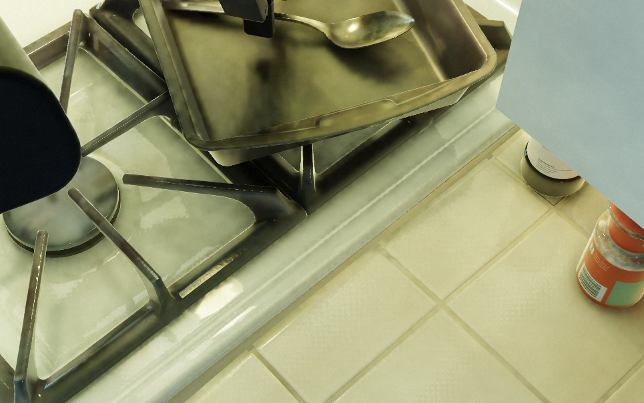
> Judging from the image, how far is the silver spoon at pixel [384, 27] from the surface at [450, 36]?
Best guess: 5.1 cm.
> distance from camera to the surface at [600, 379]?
The surface at [600, 379] sits about 59.4 cm away.
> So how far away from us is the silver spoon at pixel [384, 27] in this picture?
About 70.2 cm.
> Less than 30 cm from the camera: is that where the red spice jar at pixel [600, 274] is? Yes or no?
no
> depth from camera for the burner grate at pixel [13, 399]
That's 58.0 cm.
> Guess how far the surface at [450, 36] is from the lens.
That's 68.0 cm.
